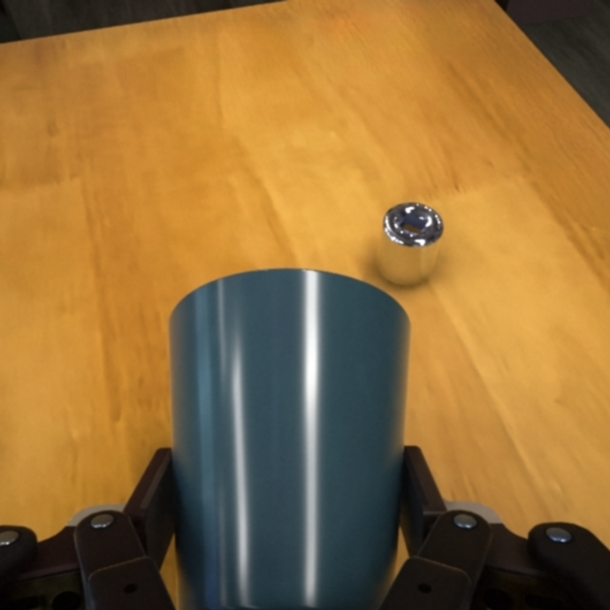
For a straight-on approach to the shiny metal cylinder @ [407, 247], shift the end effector 0.049 metres right and 0.058 metres up.
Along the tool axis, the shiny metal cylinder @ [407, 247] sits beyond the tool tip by 0.091 metres.
